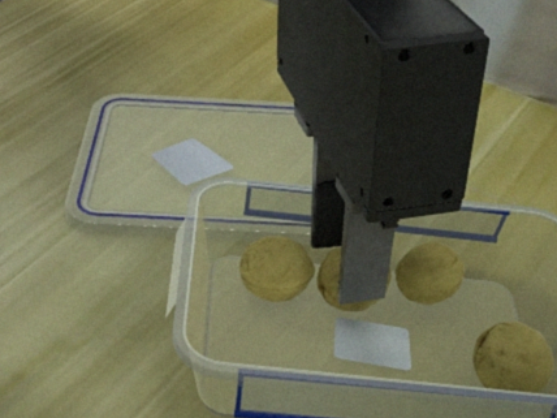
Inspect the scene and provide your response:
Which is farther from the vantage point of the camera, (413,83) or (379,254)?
(379,254)

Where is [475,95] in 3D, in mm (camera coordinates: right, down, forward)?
(79, -46, 382)

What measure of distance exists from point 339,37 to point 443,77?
59 mm

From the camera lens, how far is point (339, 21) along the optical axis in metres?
0.407

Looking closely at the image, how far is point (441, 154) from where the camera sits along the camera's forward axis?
39.4 centimetres

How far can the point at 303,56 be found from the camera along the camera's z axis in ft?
1.539

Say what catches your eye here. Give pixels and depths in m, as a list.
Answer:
- walnut [499, 362]: 0.475 m

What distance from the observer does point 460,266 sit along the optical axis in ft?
1.745

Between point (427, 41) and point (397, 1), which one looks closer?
point (427, 41)

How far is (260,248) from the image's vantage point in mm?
515

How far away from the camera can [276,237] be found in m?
0.521

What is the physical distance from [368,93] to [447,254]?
175 millimetres

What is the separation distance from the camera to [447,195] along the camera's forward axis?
0.407m

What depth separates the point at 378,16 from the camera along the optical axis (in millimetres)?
384

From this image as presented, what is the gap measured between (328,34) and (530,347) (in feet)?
0.618

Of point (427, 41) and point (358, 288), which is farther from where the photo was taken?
point (358, 288)

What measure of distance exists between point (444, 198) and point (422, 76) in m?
0.063

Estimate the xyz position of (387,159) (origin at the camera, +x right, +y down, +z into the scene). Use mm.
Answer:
(45, -21, 388)
